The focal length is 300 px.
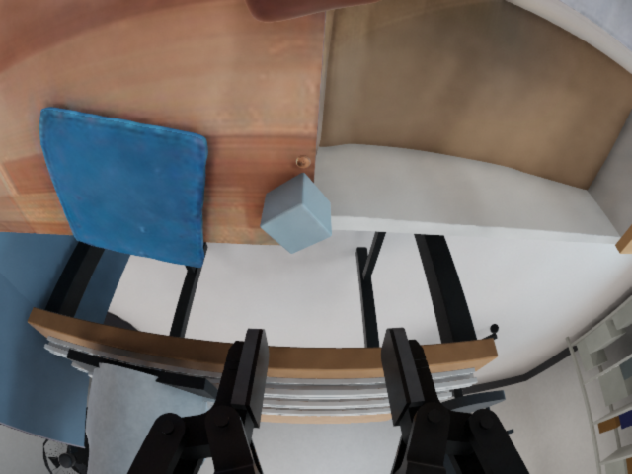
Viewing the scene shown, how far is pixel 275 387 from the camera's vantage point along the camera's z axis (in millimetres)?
288

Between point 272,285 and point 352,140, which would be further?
point 272,285

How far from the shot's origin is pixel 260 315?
1373mm

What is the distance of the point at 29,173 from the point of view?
125 mm

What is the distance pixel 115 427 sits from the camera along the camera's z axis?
187mm

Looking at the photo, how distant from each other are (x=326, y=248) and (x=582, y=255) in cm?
131.0

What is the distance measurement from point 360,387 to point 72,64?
358 millimetres

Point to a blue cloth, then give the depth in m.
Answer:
(130,171), 0.127 m

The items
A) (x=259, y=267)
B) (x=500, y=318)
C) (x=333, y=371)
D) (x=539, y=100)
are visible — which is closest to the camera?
(x=539, y=100)

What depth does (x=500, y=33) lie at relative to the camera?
15.4 cm

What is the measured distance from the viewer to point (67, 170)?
123mm

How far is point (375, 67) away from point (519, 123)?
0.14 metres

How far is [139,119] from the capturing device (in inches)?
4.41

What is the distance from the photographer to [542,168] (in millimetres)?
232

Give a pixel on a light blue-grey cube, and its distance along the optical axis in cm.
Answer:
(301, 212), 12.4 cm

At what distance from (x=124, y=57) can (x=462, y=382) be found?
405 mm

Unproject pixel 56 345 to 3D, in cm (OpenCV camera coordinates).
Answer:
(-35.8, 14.9, 27.6)

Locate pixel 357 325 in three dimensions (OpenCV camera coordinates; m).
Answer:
(0.215, 0.452, 1.454)

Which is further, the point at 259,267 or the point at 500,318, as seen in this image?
the point at 500,318
